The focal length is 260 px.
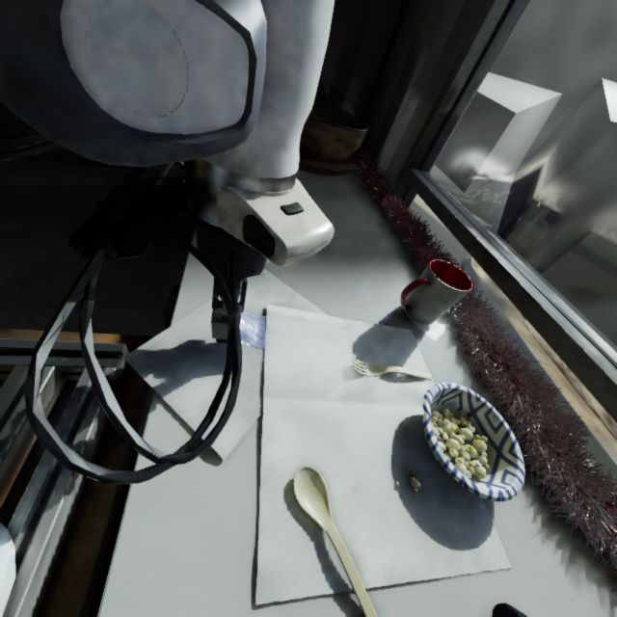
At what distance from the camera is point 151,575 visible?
0.219 meters

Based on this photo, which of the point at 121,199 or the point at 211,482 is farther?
the point at 211,482

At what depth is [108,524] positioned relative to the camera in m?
0.280

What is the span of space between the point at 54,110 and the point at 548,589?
562 millimetres

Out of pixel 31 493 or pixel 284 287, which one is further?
pixel 284 287

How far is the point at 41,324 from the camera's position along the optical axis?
1.138 meters

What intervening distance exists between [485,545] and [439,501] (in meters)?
0.061

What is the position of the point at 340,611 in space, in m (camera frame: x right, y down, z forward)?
(0.029, 0.276, 0.234)

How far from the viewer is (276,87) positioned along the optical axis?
0.474ft

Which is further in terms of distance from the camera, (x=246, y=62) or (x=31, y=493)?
(x=31, y=493)

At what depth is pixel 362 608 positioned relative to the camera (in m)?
0.234

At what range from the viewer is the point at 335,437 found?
33.1 centimetres

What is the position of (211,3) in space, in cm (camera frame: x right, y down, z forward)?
(-3.5, -11.1, 9.4)

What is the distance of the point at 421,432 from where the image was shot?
1.214 ft

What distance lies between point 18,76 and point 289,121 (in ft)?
0.407

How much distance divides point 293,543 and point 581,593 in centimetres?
34.2

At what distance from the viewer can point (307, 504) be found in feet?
0.902
